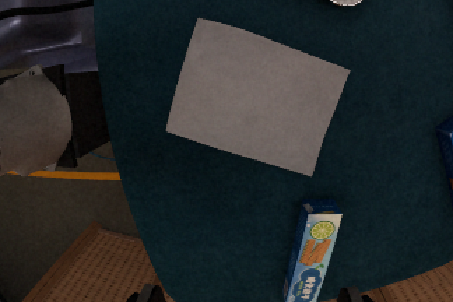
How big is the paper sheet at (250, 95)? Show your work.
Physical span ~ 20.9 cm
Edges: (180, 72), (329, 122)
Span in pixels = sqrt((329 - 180)**2 + (122 - 72)**2) = 157 px
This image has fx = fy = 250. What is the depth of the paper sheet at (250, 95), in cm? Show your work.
Distance = focal length * physical span / span in pixels = 250 * 20.9 / 157 = 33.3 cm
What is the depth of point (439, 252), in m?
0.39
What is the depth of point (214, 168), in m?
0.34
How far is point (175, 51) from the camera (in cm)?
30.7
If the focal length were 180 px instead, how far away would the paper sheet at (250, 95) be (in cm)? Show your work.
Distance = focal length * physical span / span in pixels = 180 * 20.9 / 157 = 24.0 cm
